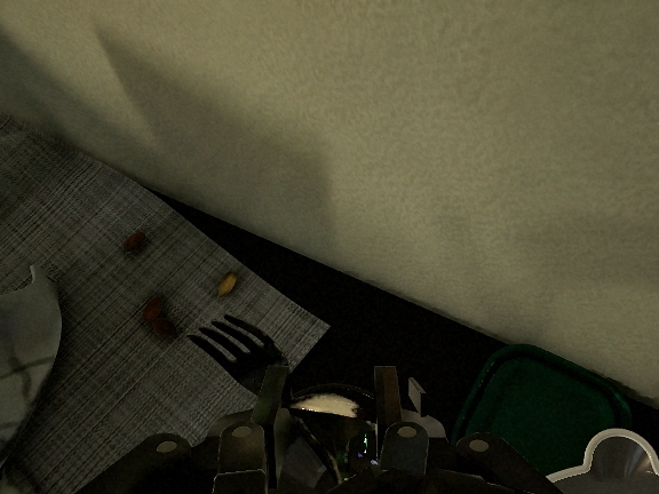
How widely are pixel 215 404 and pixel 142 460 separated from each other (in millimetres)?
230

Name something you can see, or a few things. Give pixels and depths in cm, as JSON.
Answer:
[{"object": "silver fork", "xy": [266, 355], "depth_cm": 25.0}]

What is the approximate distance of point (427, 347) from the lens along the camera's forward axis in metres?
0.386

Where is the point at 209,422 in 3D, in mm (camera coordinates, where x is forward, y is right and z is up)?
(376, -72, -106)

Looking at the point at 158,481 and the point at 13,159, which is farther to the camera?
the point at 13,159

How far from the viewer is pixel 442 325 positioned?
39.3 centimetres

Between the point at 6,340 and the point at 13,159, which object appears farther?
the point at 13,159

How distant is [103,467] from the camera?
37.1 cm

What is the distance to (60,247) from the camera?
458 millimetres

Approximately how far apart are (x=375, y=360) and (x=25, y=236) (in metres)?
0.278

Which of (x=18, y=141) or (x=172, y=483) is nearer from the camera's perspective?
(x=172, y=483)

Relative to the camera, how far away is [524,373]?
366 mm

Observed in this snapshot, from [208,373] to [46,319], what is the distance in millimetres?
113

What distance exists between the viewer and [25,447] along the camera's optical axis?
0.384 m

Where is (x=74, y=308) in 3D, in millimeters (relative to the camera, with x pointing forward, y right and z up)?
(431, -174, -42)

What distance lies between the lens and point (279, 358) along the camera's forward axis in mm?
253

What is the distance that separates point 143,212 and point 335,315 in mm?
170

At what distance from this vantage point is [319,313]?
1.337ft
